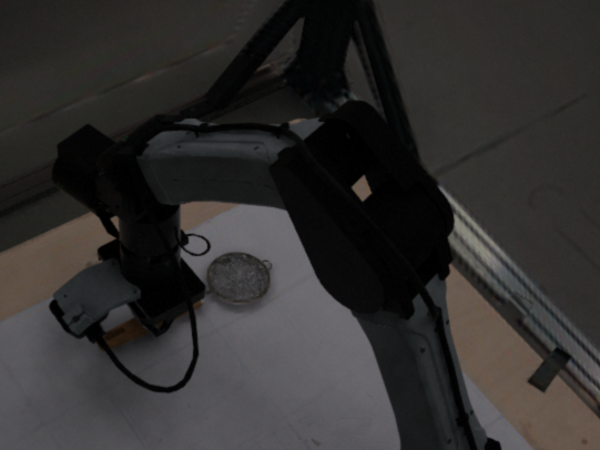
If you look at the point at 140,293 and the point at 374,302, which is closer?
the point at 374,302

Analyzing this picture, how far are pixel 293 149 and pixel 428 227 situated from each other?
0.112m

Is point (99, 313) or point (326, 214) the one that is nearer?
point (326, 214)

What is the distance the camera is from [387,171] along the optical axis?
0.704 m

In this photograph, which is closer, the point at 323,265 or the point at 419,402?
the point at 323,265

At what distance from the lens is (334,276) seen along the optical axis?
0.706 meters

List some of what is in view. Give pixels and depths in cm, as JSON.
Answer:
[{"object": "round metal mesh strainer", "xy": [265, 269], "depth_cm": 112.1}]

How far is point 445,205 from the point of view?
28.30 inches

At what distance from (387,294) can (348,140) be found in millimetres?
121

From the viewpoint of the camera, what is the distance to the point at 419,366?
2.442ft

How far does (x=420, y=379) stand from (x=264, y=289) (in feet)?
1.237

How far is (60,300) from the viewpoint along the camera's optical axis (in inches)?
37.89

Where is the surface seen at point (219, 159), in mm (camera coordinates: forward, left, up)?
(756, 61, 50)

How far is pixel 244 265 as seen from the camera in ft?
3.630

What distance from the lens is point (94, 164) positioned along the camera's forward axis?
90.3cm

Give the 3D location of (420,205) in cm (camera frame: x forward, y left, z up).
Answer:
(70.8, -8.6, 1.4)

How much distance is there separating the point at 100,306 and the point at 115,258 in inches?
2.43

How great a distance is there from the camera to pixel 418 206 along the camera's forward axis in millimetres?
707
